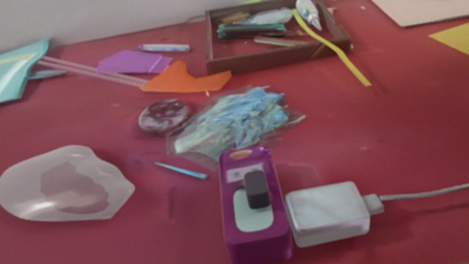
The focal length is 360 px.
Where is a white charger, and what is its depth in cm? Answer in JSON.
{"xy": [347, 216], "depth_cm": 28.2}
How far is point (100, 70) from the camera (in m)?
0.63
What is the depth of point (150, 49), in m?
0.67
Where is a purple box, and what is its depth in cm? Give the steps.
Pixel: (255, 234)
Opposite edges: (221, 212), (283, 200)
Apparent span = √((283 - 221)² + (212 - 200)²) = 63 px
Physical span ≈ 5.2 cm
Depth = focal length · physical span / apparent span = 360 · 5.2 / 63 = 29.7 cm
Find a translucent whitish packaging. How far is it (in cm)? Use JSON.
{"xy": [53, 186], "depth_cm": 37.7}
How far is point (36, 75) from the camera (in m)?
0.65
